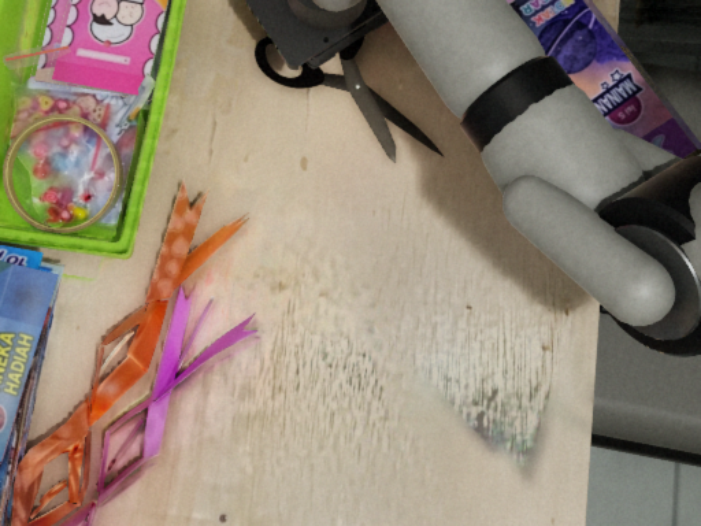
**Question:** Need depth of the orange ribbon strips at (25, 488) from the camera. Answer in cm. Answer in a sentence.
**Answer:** Judging by eye, the orange ribbon strips at (25, 488) are 90.5 centimetres from the camera.

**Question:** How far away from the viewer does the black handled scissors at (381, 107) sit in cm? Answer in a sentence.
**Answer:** The depth of the black handled scissors at (381, 107) is 98.2 centimetres.

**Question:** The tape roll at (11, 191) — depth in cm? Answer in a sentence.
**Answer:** The z-distance from the camera to the tape roll at (11, 191) is 96.2 centimetres.

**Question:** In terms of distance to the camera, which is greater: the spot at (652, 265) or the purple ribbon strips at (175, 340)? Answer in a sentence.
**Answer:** Given the spot at (652, 265) and the purple ribbon strips at (175, 340), the farther one from the lens is the purple ribbon strips at (175, 340).

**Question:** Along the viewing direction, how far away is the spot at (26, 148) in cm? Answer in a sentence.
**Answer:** The spot at (26, 148) sits 97.0 centimetres from the camera.

